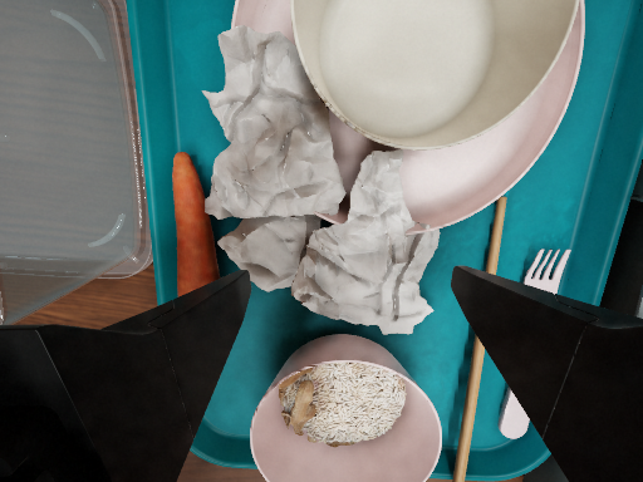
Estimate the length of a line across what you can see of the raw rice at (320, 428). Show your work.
True size ≈ 3.2 cm
Opposite edges: (302, 428), (341, 428)
Apparent size = 341 - 302 = 39 px
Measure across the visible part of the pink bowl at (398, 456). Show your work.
True size ≈ 11.2 cm
Opposite edges: (257, 407), (434, 407)
Apparent size = 434 - 257 = 177 px
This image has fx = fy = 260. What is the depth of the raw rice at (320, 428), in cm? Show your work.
Depth = focal length · true size / apparent size = 260 · 3.2 / 39 = 21.3 cm
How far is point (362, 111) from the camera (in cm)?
15.8
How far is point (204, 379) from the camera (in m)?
0.076
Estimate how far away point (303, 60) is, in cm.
11.3
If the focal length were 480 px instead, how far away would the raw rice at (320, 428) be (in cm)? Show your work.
Depth = focal length · true size / apparent size = 480 · 3.2 / 39 = 39.4 cm
